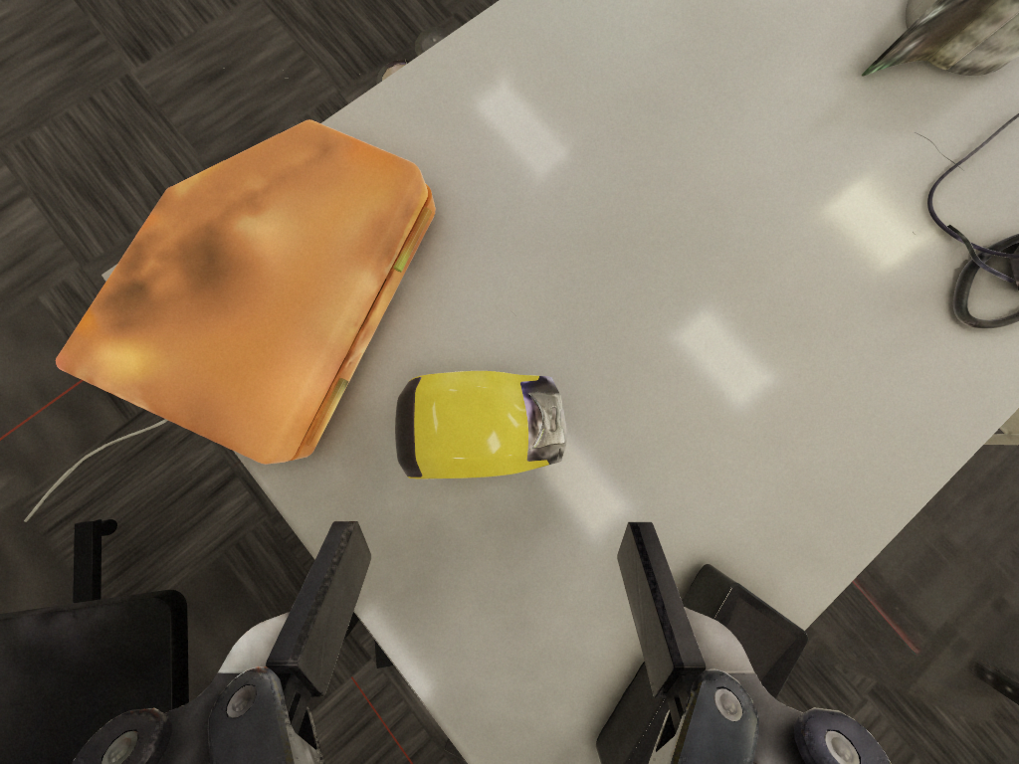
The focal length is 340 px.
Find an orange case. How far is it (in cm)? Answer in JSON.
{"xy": [192, 294], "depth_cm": 18.6}
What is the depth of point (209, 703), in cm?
7.4
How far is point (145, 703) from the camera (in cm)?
32.7
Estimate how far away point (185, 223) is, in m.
0.190
